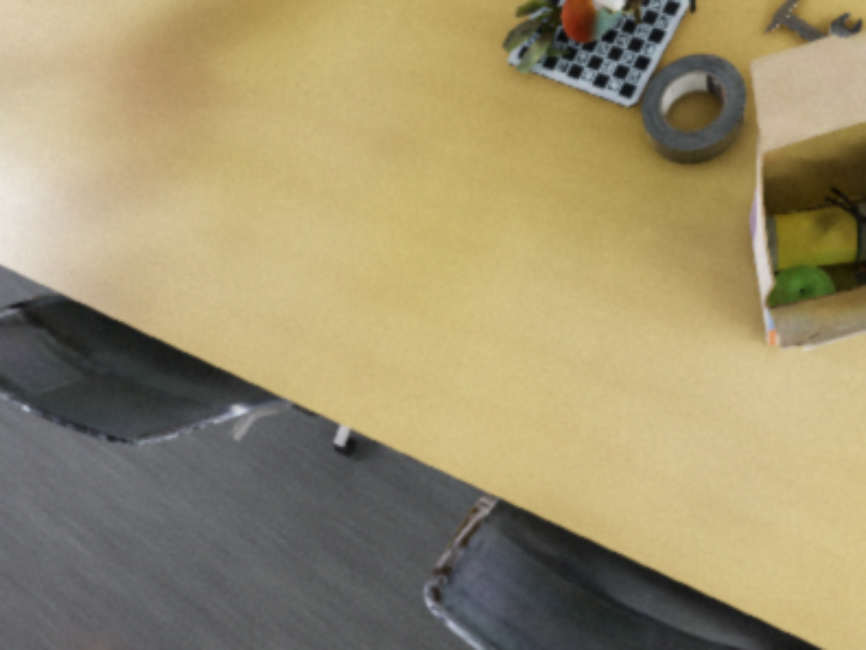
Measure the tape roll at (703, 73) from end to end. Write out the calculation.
Real size ≈ 13.4 cm
Opposite edges: (693, 55), (693, 164)
Size in the image = 164 - 55 = 109 px
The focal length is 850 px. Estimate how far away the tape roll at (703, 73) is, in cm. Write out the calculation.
Depth = focal length × real size / size in the image = 850 × 13.4 / 109 = 104.5 cm
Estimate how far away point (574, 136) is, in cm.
117.6
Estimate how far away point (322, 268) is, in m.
1.290
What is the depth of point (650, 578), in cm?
120.8
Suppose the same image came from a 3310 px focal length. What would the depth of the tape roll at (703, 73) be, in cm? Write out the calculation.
Depth = focal length × real size / size in the image = 3310 × 13.4 / 109 = 406.9 cm
